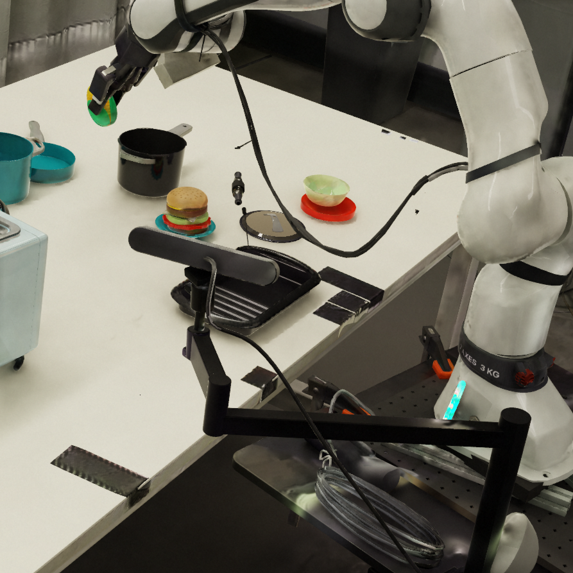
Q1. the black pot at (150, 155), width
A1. 0.11 m

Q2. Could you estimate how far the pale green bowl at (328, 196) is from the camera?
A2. 2.51 m

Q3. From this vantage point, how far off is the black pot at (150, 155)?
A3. 2.43 m

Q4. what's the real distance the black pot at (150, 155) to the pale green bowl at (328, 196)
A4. 0.32 m

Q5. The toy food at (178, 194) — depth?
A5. 2.35 m

